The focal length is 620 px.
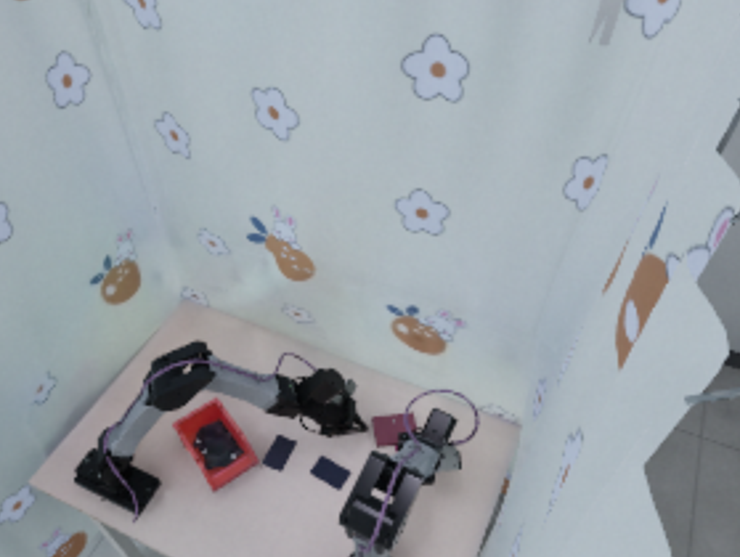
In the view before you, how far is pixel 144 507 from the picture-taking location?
1333 millimetres

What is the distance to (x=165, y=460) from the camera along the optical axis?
1434mm

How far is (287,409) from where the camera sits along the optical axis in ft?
4.222

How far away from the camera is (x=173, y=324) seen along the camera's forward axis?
1.720 metres

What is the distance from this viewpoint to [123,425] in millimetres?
1213

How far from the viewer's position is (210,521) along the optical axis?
133.6 centimetres

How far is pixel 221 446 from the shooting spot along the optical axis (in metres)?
1.447

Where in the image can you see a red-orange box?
(218, 476)
